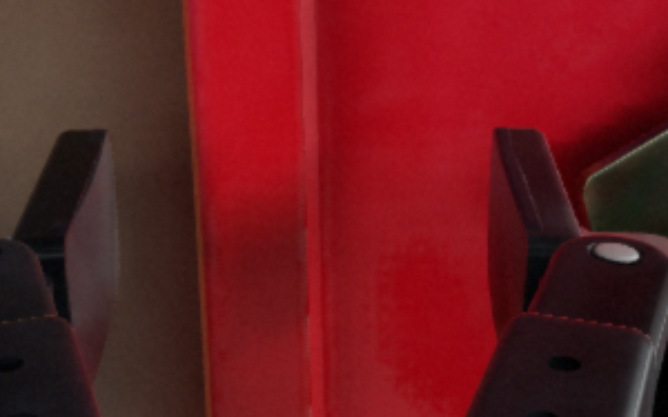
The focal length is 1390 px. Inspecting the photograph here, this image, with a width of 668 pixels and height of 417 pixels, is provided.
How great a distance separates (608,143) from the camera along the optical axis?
236 mm

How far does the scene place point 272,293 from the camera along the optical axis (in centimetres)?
19.5

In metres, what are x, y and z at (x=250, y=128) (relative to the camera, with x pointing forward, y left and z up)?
(0.184, 0.011, 0.011)

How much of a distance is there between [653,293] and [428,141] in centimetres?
10.4

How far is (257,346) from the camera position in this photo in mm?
197

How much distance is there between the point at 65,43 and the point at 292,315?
2.11 inches

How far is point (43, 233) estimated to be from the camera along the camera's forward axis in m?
0.142

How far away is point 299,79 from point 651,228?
7.2 centimetres

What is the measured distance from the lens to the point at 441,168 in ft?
0.751

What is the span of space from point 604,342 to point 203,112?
8.7 cm

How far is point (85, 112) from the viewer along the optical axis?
212mm

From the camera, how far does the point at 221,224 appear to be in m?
0.189

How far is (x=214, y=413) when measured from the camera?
0.201 metres

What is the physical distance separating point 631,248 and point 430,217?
10.0 cm

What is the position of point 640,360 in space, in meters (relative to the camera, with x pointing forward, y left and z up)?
(0.106, -0.023, -0.011)

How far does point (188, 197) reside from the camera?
222mm

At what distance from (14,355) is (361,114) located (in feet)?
0.399

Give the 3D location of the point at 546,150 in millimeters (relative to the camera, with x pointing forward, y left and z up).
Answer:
(165, -25, 7)
